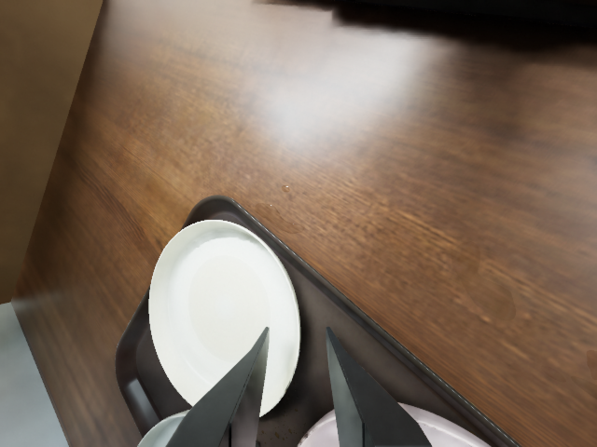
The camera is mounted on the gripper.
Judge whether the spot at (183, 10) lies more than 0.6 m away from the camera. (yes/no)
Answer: no
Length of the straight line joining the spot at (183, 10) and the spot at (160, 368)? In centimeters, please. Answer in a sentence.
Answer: The distance from the spot at (183, 10) to the spot at (160, 368) is 47.6 cm.
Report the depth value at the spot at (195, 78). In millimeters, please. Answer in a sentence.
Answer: In camera coordinates, the spot at (195, 78) has a depth of 228 mm.
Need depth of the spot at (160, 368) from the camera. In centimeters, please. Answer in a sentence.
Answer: The range from the camera to the spot at (160, 368) is 22.5 cm.
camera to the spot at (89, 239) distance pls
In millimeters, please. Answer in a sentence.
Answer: Along the camera's viewing axis, the spot at (89, 239) is 308 mm out.
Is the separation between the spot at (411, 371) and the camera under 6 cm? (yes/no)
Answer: no
